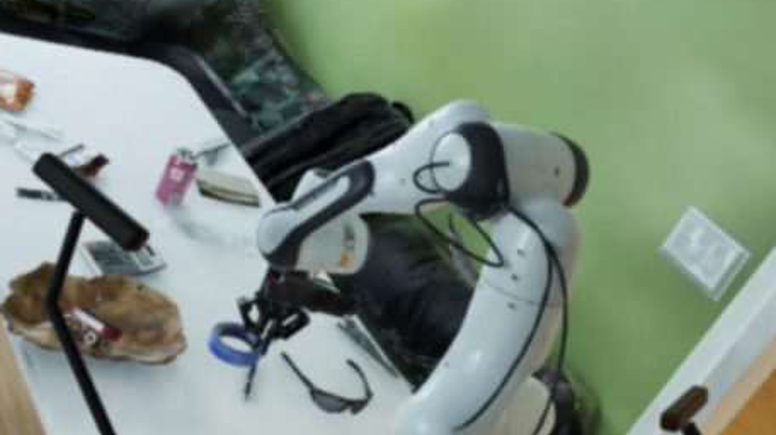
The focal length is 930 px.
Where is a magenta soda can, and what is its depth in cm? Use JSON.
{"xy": [172, 187], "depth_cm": 206.5}
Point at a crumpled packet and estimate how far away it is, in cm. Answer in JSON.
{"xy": [22, 90], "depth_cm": 219.7}
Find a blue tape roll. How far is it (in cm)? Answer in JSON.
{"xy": [230, 328], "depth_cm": 164.5}
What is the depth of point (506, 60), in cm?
255.5
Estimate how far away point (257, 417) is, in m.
1.643
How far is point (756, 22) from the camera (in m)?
1.994
